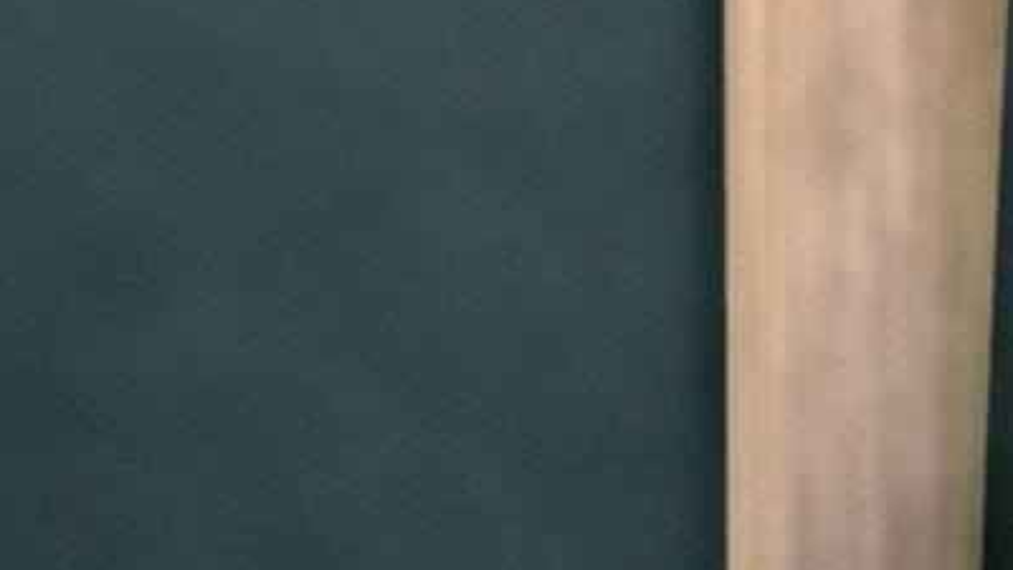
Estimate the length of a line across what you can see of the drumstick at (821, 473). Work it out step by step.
Real span ≈ 1.5 cm
Opposite edges: (727, 473), (985, 473)
Span in the image = 985 − 727 = 258 px
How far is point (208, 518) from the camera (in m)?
0.137
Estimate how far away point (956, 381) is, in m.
0.119
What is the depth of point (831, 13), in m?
0.108
